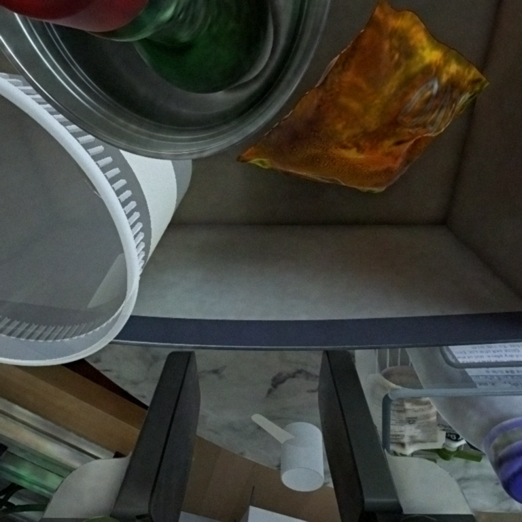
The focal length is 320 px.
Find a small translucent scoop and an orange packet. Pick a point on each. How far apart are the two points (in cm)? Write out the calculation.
Small translucent scoop: pixel (301, 450), depth ≈ 32.2 cm
Orange packet: pixel (383, 66), depth ≈ 9.9 cm
Offset in the image plane ≈ 25.4 cm
Depth offset = 32.2 − 9.9 = 22.3 cm
Distance = √(offset in the image plane² + depth offset²) = √(25.4² + 22.3²) = 33.8 cm
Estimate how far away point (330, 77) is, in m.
0.108
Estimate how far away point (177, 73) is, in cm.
10.3
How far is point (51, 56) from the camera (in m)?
0.101
